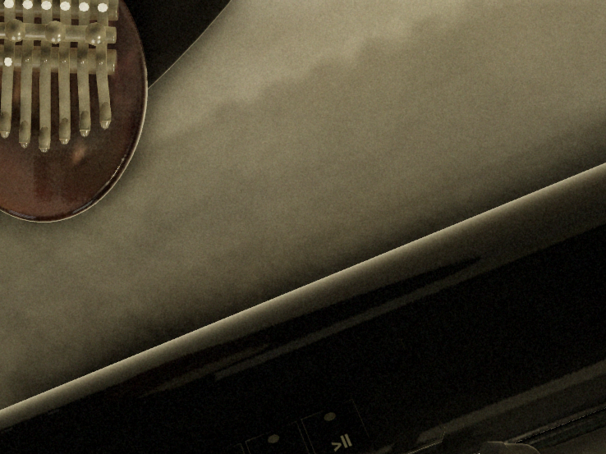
[request] would 30 centimeters of forward travel leave the gripper short of the small kalimba at (20, 80)
[reply] Nope
[request] To center the gripper on the small kalimba at (20, 80), go left or right? Answer in a sentence.
[reply] That's left.
[request] how far do I still have to push forward to be even with the point at (589, 165)
Tell me briefly.
[reply] About 12.7 centimeters.
[request] Can you see if the point at (589, 165) is left of the fingertips?
[reply] Nope
